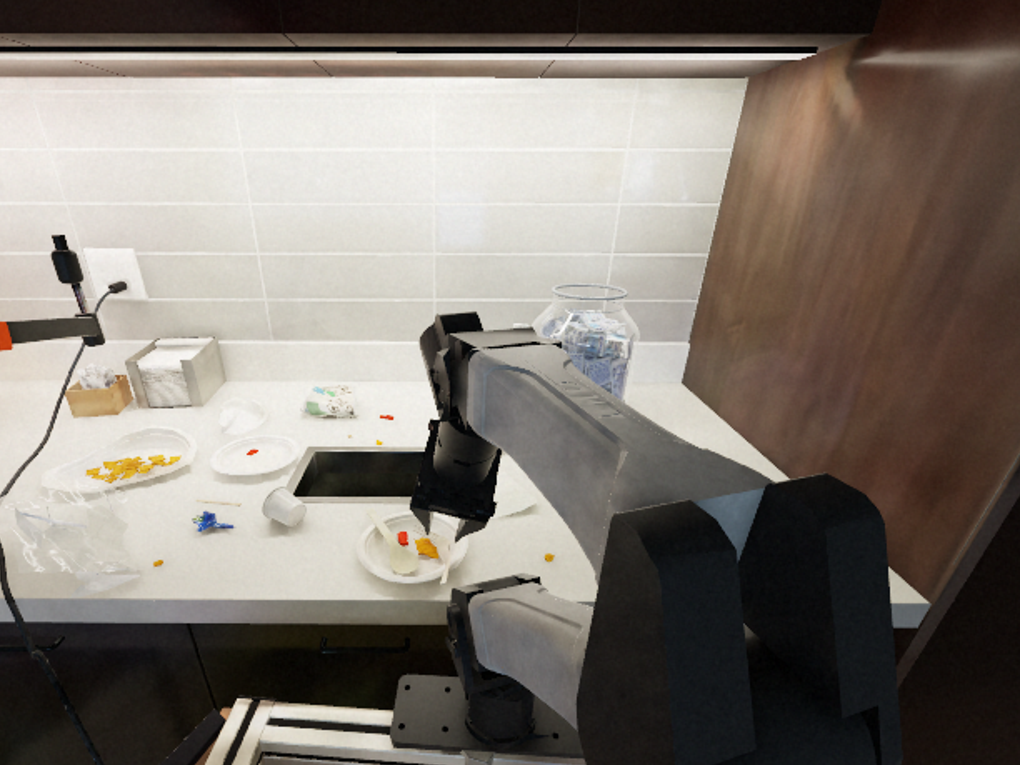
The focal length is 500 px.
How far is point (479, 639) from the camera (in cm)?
38.7
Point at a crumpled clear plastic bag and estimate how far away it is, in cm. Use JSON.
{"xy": [70, 519], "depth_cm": 70.1}
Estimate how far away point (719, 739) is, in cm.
15.1
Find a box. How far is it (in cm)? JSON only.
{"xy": [92, 404], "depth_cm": 105.9}
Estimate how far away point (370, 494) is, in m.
1.338
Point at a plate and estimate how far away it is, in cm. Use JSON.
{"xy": [242, 464], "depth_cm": 89.3}
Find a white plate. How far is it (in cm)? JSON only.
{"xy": [369, 557], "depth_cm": 65.7}
